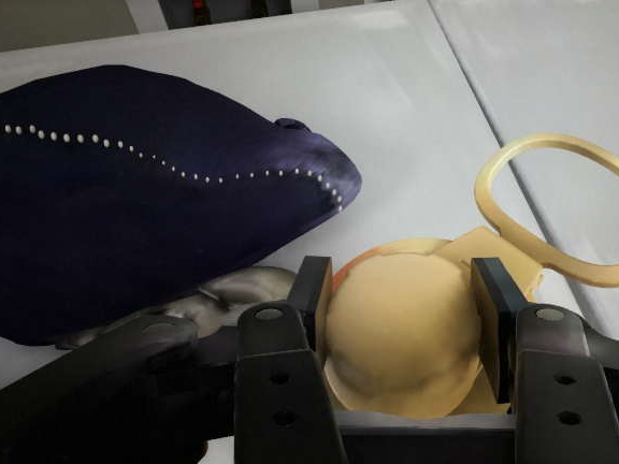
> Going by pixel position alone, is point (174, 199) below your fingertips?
No.
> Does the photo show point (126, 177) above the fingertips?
Yes.
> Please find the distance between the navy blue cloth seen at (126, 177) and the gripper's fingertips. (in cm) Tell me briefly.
Close to 30 cm.
